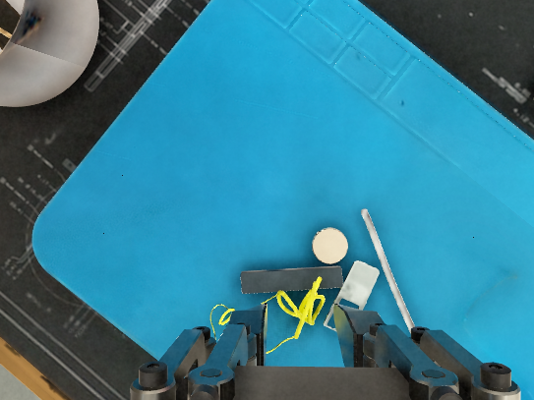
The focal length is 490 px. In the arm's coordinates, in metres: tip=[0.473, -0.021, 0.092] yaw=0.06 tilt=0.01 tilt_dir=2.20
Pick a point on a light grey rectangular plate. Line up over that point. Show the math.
Light grey rectangular plate: pixel (363, 284)
Where the gripper would land: (298, 300)
Error right in the picture ≈ 0.032 m
Error up in the picture ≈ 0.008 m
Picture right, in the arm's axes = (cos(yaw), sin(yaw)) = (cos(0.06), sin(0.06)) = (0.998, 0.060)
Picture up, in the arm's axes = (-sin(yaw), cos(yaw)) = (-0.060, 0.998)
Move = error right · picture right + error up · picture up = 0.032 · (0.998, 0.060) + 0.008 · (-0.060, 0.998) = (0.031, 0.010) m
Target = tip + move = (0.473, -0.021) + (0.031, 0.010) = (0.504, -0.011) m
Length of the move = √(0.031² + 0.010²) = 0.033 m
Lined up before the move (within 0.02 m)? 0.033 ≥ 0.02, so no
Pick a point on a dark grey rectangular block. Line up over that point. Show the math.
Dark grey rectangular block: pixel (265, 285)
Where the gripper would land: (298, 300)
Error right in the picture ≈ -0.016 m
Error up in the picture ≈ 0.009 m
Picture right, in the arm's axes = (cos(yaw), sin(yaw)) = (cos(0.06), sin(0.06)) = (0.998, 0.060)
Picture up, in the arm's axes = (-sin(yaw), cos(yaw)) = (-0.060, 0.998)
Move = error right · picture right + error up · picture up = -0.016 · (0.998, 0.060) + 0.009 · (-0.060, 0.998) = (-0.017, 0.008) m
Target = tip + move = (0.473, -0.021) + (-0.017, 0.008) = (0.456, -0.013) m
Length of the move = √((-0.017)² + 0.008²) = 0.019 m
Lined up before the move (within 0.02 m)? 0.019 < 0.02, so yes
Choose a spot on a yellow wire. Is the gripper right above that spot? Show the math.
Yellow wire: pixel (313, 292)
Where the gripper would land: (298, 300)
Error right in the picture ≈ 0.006 m
Error up in the picture ≈ 0.007 m
Picture right, in the arm's axes = (cos(yaw), sin(yaw)) = (cos(0.06), sin(0.06)) = (0.998, 0.060)
Picture up, in the arm's axes = (-sin(yaw), cos(yaw)) = (-0.060, 0.998)
Move = error right · picture right + error up · picture up = 0.006 · (0.998, 0.060) + 0.007 · (-0.060, 0.998) = (0.006, 0.007) m
Target = tip + move = (0.473, -0.021) + (0.006, 0.007) = (0.479, -0.014) m
Length of the move = √(0.006² + 0.007²) = 0.009 m
Lined up (within 0.02 m)? 0.009 < 0.02, so yes
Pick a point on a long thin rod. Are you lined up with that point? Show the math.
Long thin rod: pixel (410, 326)
Where the gripper would land: (298, 300)
Error right in the picture ≈ 0.054 m
Error up in the picture ≈ -0.012 m
Picture right, in the arm's axes = (cos(yaw), sin(yaw)) = (cos(0.06), sin(0.06)) = (0.998, 0.060)
Picture up, in the arm's axes = (-sin(yaw), cos(yaw)) = (-0.060, 0.998)
Move = error right · picture right + error up · picture up = 0.054 · (0.998, 0.060) + (-0.012) · (-0.060, 0.998) = (0.055, -0.009) m
Target = tip + move = (0.473, -0.021) + (0.055, -0.009) = (0.528, -0.030) m
Length of the move = √(0.055² + (-0.009)²) = 0.056 m
Lined up (within 0.02 m)? 0.056 ≥ 0.02, so no
